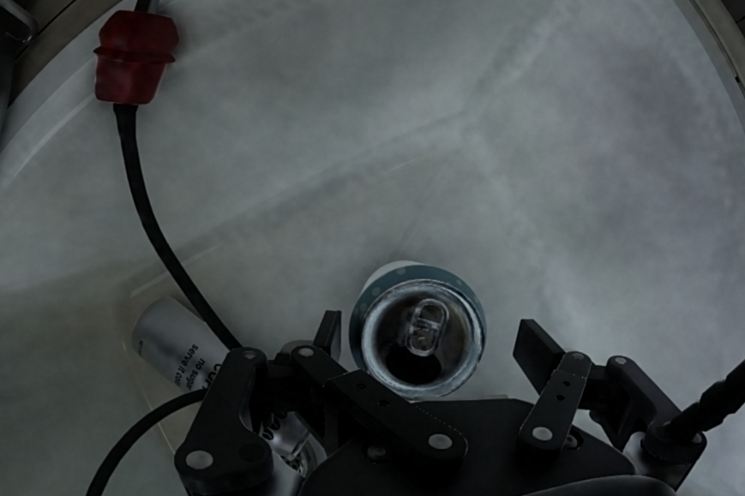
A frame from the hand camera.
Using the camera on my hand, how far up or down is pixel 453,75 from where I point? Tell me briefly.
Roughly 13.4 centimeters up.

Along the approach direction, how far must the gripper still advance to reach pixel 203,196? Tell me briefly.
Estimated 3.2 centimeters.

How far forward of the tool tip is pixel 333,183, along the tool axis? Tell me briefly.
Approx. 10.8 centimeters.

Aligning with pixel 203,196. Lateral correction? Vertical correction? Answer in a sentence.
The move is 12.9 centimeters left and 6.6 centimeters up.

